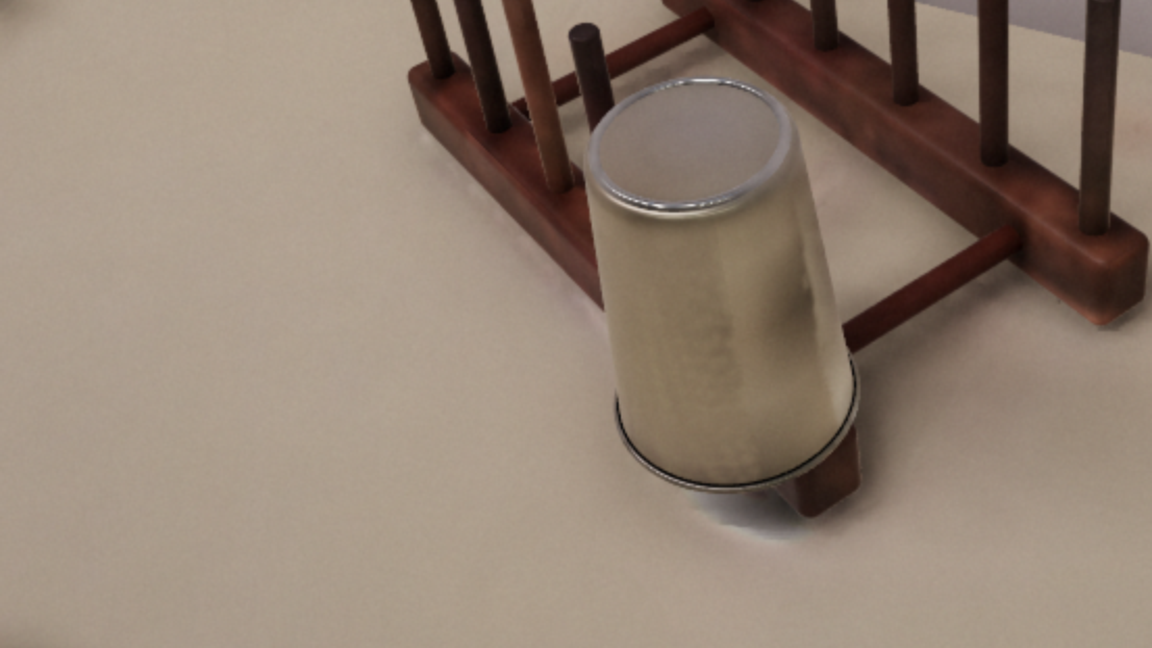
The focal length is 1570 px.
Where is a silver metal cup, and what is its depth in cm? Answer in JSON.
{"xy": [692, 155], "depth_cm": 33.2}
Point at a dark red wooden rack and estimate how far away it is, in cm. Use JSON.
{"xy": [1011, 192], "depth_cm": 43.1}
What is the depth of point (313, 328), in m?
0.47
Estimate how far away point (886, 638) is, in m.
0.36
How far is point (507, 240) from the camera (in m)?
0.48
